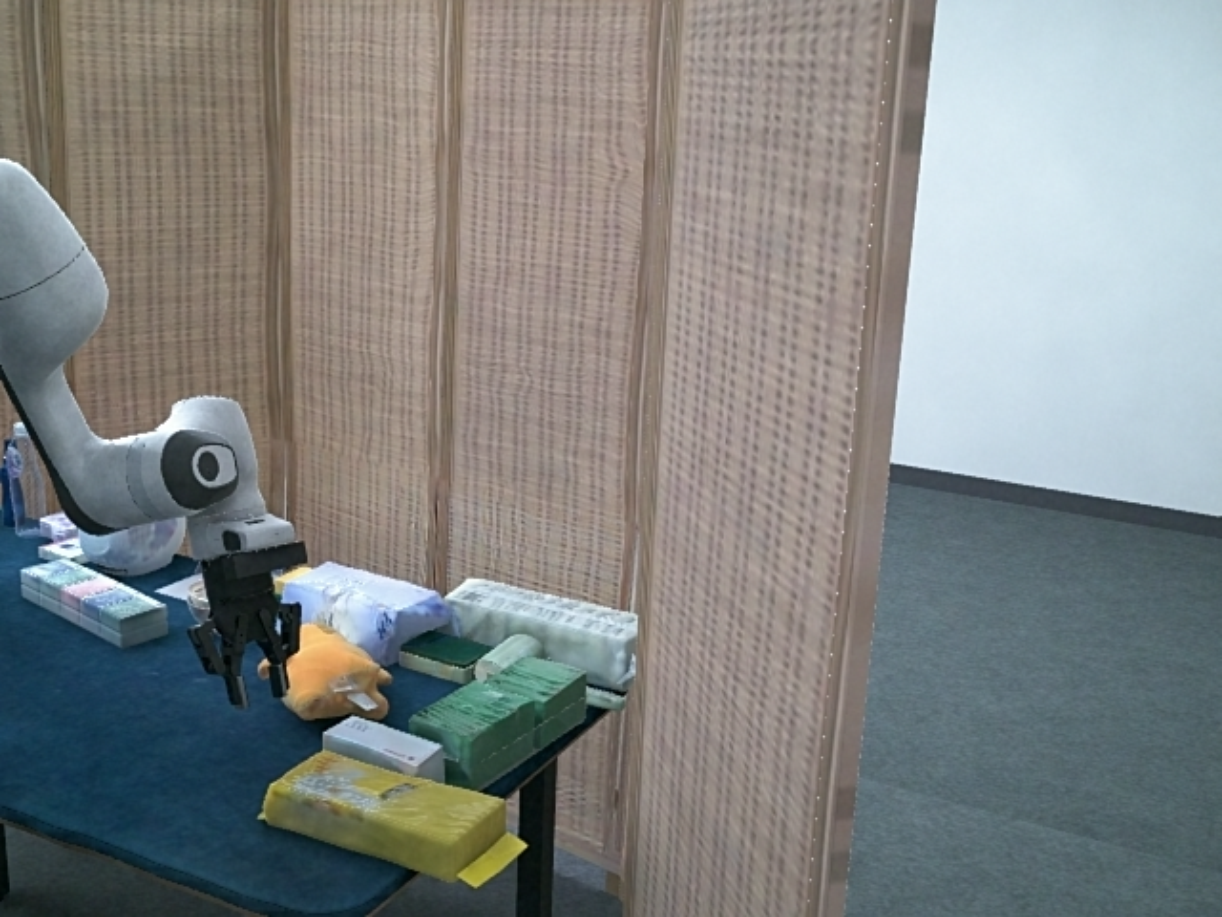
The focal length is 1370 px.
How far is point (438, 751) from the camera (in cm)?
155.0
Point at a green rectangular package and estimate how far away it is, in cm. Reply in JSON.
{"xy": [480, 782], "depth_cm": 157.2}
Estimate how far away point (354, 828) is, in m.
1.434
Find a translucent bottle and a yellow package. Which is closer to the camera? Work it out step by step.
Translucent bottle: pixel (21, 484), depth ≈ 230.1 cm
Yellow package: pixel (426, 814), depth ≈ 142.5 cm
Depths: 142.5 < 230.1
Answer: yellow package
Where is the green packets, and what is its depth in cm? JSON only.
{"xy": [558, 686], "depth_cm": 170.2}
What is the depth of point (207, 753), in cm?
163.8
